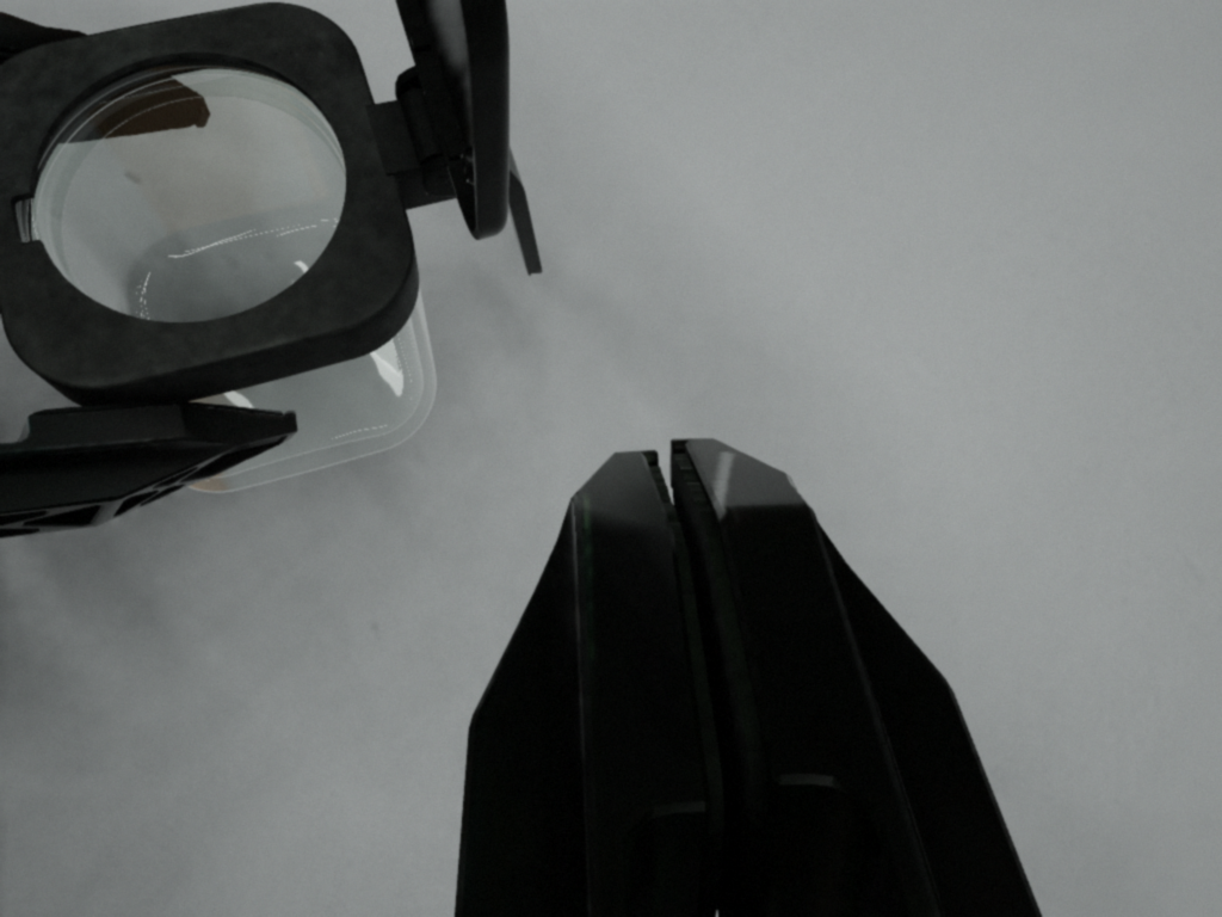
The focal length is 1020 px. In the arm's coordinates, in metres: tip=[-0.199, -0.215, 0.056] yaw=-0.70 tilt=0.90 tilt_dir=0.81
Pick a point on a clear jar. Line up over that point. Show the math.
Clear jar: at (156, 244)
Going straight down, the gripper lands at: (573, 640)
Gap right in the image: about -0.109 m
Gap up in the image: about 0.102 m
Image right, in the arm's axes = (cos(yaw), sin(yaw)) = (cos(-0.70), sin(-0.70)) = (0.765, -0.644)
Image up, in the arm's axes = (-sin(yaw), cos(yaw)) = (0.644, 0.765)
Move = gap right * image right + gap up * image up = -0.109 * (0.765, -0.644) + 0.102 * (0.644, 0.765) = (-0.018, 0.148) m
Target = tip + move = (-0.199, -0.215) + (-0.018, 0.148) = (-0.217, -0.067) m
Length of the move = sqrt((-0.018)^2 + 0.148^2) = 0.149 m
Lined up before moving (within 0.02 m)? 0.149 >= 0.02, so no
